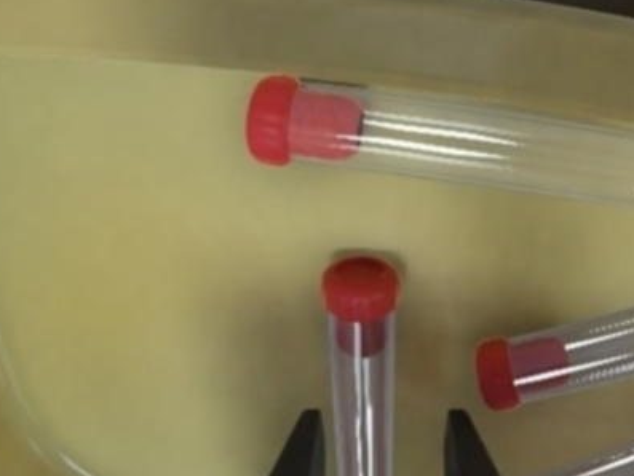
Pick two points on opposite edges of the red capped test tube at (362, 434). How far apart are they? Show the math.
Physical size ~ 1.1 cm
Edges: (335, 434), (392, 434)
Apparent size = 392 - 335 = 57 px
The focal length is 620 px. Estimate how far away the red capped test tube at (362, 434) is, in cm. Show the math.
Distance = focal length * physical size / apparent size = 620 * 1.1 / 57 = 12.0 cm
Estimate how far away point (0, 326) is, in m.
0.132
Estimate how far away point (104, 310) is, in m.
0.123
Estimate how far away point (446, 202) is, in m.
0.101
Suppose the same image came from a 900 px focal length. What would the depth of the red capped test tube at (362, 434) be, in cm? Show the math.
Distance = focal length * physical size / apparent size = 900 * 1.1 / 57 = 17.4 cm
